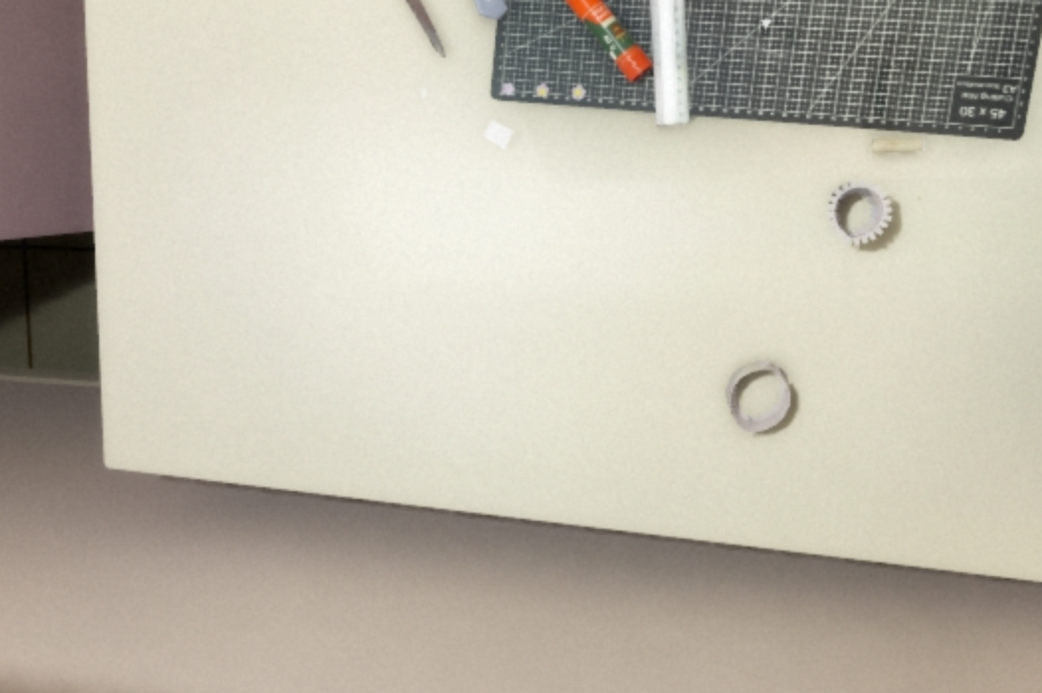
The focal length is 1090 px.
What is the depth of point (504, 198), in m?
1.024
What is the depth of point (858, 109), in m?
0.927
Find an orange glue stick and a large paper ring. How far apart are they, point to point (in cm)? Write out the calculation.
Orange glue stick: at (630, 58), depth ≈ 94.6 cm
Large paper ring: at (739, 414), depth ≈ 99.2 cm
Offset in the image plane ≈ 33.0 cm
Depth offset = 99.2 − 94.6 = 4.6 cm
Total distance = √(offset in the image plane² + depth offset²) = √(33.0² + 4.6²) = 33.3 cm
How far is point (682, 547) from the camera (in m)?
1.159
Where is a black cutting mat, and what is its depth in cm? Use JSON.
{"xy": [874, 30], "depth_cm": 91.5}
